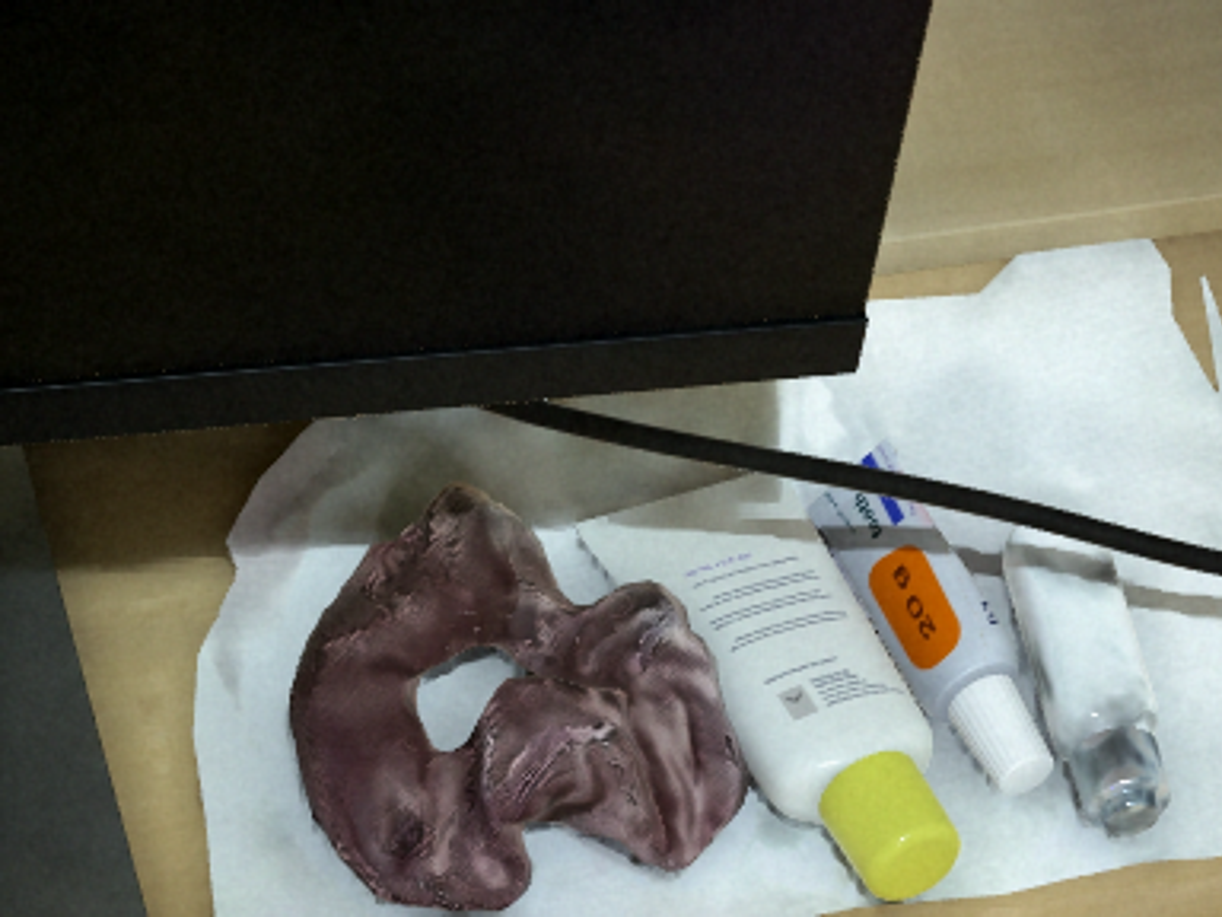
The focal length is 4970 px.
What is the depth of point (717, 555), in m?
1.14
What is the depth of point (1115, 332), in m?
1.22
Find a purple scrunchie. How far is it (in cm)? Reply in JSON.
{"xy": [437, 832], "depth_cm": 107.6}
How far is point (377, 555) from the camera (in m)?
1.11
